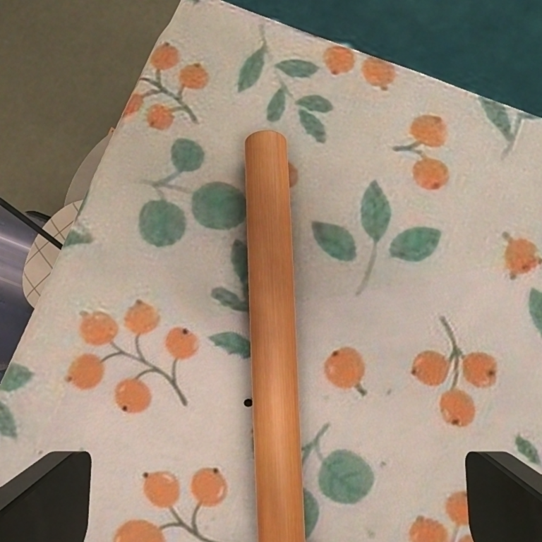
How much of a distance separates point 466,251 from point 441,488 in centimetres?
14.5

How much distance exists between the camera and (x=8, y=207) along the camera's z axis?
0.281 m

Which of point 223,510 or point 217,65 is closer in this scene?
point 223,510

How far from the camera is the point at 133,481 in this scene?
154 mm

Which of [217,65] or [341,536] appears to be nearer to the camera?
[341,536]

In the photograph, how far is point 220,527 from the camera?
15.2 cm

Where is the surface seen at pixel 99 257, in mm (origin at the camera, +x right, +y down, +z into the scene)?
(-109, -8, 164)

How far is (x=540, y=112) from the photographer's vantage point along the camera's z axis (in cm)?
17.7

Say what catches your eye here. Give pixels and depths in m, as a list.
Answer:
- rolling pin (264, 235): 0.141 m

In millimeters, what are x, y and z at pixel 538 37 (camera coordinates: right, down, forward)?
(188, -164, 182)

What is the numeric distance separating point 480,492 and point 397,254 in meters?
0.131

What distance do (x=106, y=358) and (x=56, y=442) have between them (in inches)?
2.20

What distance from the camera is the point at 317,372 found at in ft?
0.523

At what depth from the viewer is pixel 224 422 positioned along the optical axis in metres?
0.157

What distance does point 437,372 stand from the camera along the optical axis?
16.1cm

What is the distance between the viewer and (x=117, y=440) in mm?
155

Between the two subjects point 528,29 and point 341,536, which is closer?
point 341,536

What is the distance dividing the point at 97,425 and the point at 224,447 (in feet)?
0.253
